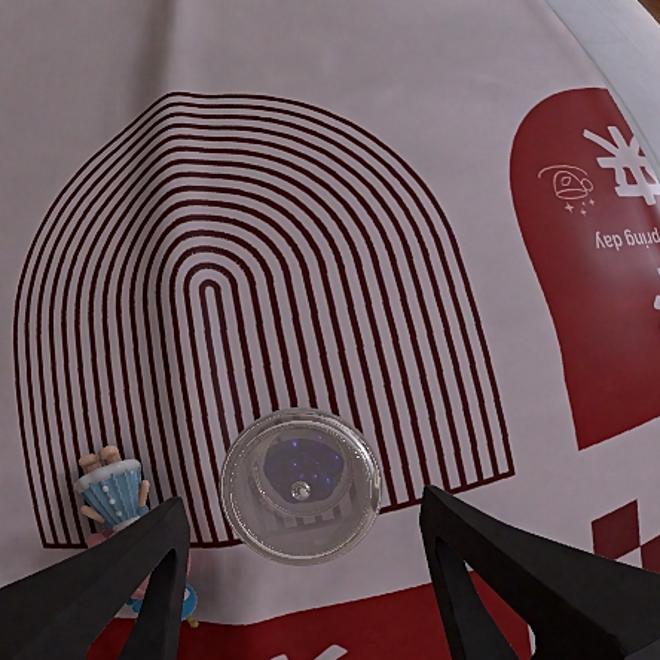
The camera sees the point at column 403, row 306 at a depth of 6.8 inches.
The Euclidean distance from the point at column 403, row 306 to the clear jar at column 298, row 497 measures 3.9 inches.
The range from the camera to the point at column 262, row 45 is 7.9 inches.
